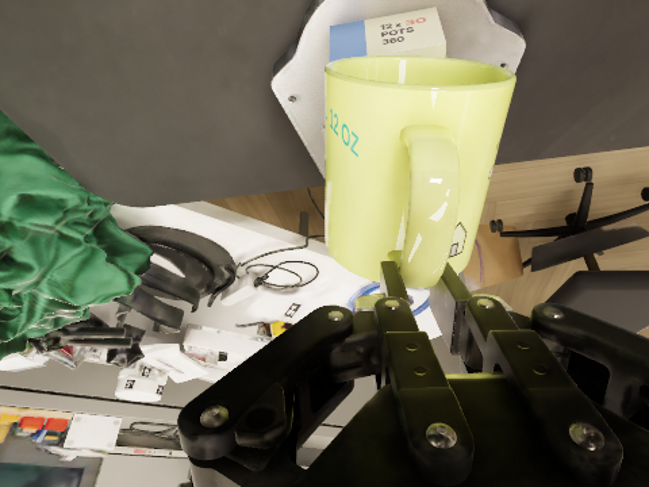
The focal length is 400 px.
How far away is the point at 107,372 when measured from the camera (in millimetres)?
1428

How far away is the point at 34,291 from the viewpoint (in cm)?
48.7

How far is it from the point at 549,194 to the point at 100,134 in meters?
1.65

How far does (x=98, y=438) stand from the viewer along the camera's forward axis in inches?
52.25

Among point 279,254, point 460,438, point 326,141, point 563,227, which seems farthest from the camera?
point 563,227

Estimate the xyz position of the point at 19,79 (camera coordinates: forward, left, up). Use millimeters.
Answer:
(335, 252, 136)

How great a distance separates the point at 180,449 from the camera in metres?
1.72

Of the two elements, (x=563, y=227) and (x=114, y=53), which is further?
(x=563, y=227)

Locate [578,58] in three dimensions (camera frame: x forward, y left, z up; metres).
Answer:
(0.307, -0.200, 0.146)

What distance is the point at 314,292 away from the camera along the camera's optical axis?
28.04 inches

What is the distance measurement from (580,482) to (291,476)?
2.05 inches

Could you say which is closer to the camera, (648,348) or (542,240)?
(648,348)

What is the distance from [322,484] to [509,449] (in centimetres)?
3.6

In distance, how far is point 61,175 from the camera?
45.5cm

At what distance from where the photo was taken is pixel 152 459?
1608 millimetres

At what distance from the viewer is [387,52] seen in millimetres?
243

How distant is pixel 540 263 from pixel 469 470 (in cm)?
168.5

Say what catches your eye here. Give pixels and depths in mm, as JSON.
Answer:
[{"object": "yellow green mug", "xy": [404, 195], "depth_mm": 170}]
